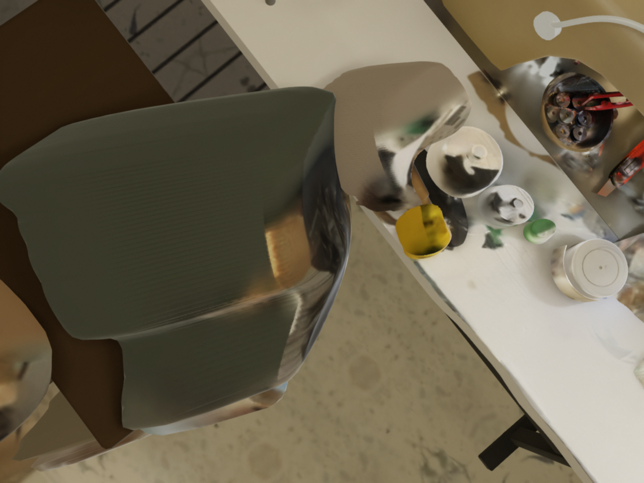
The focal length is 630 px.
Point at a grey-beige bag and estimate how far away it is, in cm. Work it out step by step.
Pixel: (424, 115)
Edge pixels: (334, 146), (463, 124)
Size in pixels = sqrt((463 - 334)^2 + (146 - 124)^2) = 131 px
Physical size: about 16.8 cm
Depth = focal length * physical size / size in pixels = 630 * 16.8 / 131 = 80.8 cm
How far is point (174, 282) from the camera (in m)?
0.781
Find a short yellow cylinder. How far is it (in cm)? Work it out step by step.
Pixel: (429, 224)
Edge pixels: (400, 241), (445, 222)
Size in pixels = sqrt((445 - 400)^2 + (241 - 222)^2) = 49 px
Physical size: about 6.1 cm
Depth = focal length * physical size / size in pixels = 630 * 6.1 / 49 = 78.4 cm
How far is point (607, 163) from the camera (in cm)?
90.2
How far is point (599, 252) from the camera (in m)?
0.841
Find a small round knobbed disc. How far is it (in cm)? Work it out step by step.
Pixel: (504, 200)
Edge pixels: (478, 209), (532, 201)
Size in pixels = sqrt((532 - 478)^2 + (209 - 201)^2) = 55 px
Physical size: about 7.0 cm
Depth = focal length * physical size / size in pixels = 630 * 7.0 / 55 = 80.2 cm
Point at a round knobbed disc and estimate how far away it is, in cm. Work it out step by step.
Pixel: (474, 163)
Edge pixels: (433, 181), (497, 144)
Size in pixels = sqrt((497 - 433)^2 + (181 - 144)^2) = 74 px
Physical size: about 9.6 cm
Depth = focal length * physical size / size in pixels = 630 * 9.6 / 74 = 81.7 cm
